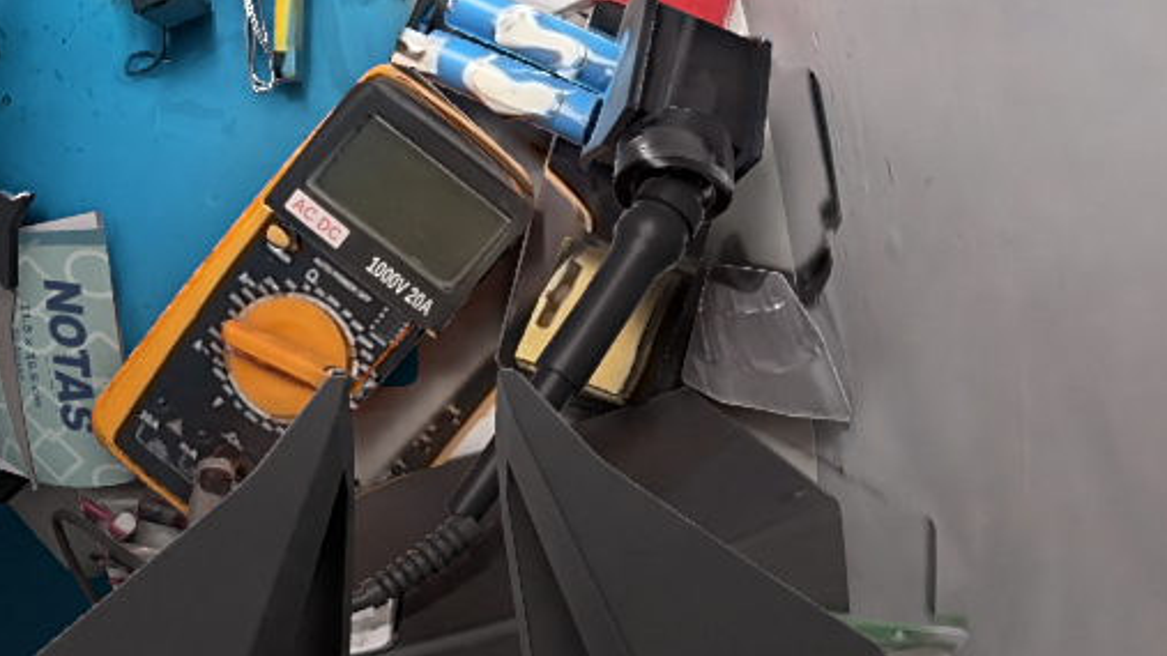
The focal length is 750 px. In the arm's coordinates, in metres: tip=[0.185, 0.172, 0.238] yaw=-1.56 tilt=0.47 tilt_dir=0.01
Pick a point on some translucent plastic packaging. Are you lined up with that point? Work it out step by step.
Translucent plastic packaging: at (763, 346)
Where the gripper would land: (417, 283)
Offset right in the picture ≈ 0.131 m
Offset up in the picture ≈ -0.028 m
Picture right, in the arm's axes = (cos(yaw), sin(yaw)) = (cos(-1.56), sin(-1.56)) = (0.011, -1.000)
Picture up, in the arm's axes = (-sin(yaw), cos(yaw)) = (1.000, 0.011)
Move = offset right × picture right + offset up × picture up = 0.131 × (0.011, -1.000) + (-0.028) × (1.000, 0.011) = (-0.027, -0.131) m
New position = tip + move = (0.185, 0.172) + (-0.027, -0.131) = (0.158, 0.041) m
Length of the move = √((-0.027)² + (-0.131)²) = 0.134 m
Lined up (within 0.02 m)? 0.134 ≥ 0.02, so no
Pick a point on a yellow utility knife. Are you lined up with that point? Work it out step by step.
Yellow utility knife: at (284, 67)
Where the gripper would land: (417, 283)
Offset right in the picture ≈ -0.047 m
Offset up in the picture ≈ 0.080 m
Picture right, in the arm's axes = (cos(yaw), sin(yaw)) = (cos(-1.56), sin(-1.56)) = (0.011, -1.000)
Picture up, in the arm's axes = (-sin(yaw), cos(yaw)) = (1.000, 0.011)
Move = offset right × picture right + offset up × picture up = -0.047 × (0.011, -1.000) + 0.080 × (1.000, 0.011) = (0.079, 0.048) m
New position = tip + move = (0.185, 0.172) + (0.079, 0.048) = (0.264, 0.220) m
Length of the move = √(0.079² + 0.048²) = 0.092 m
Lined up (within 0.02 m)? 0.092 ≥ 0.02, so no
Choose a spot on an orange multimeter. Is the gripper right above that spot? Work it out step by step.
Orange multimeter: at (196, 422)
Where the gripper would land: (417, 283)
Offset right in the picture ≈ -0.085 m
Offset up in the picture ≈ -0.050 m
Picture right, in the arm's axes = (cos(yaw), sin(yaw)) = (cos(-1.56), sin(-1.56)) = (0.011, -1.000)
Picture up, in the arm's axes = (-sin(yaw), cos(yaw)) = (1.000, 0.011)
Move = offset right × picture right + offset up × picture up = -0.085 × (0.011, -1.000) + (-0.050) × (1.000, 0.011) = (-0.051, 0.084) m
New position = tip + move = (0.185, 0.172) + (-0.051, 0.084) = (0.134, 0.256) m
Length of the move = √((-0.051)² + 0.084²) = 0.098 m
Lined up (within 0.02 m)? 0.098 ≥ 0.02, so no
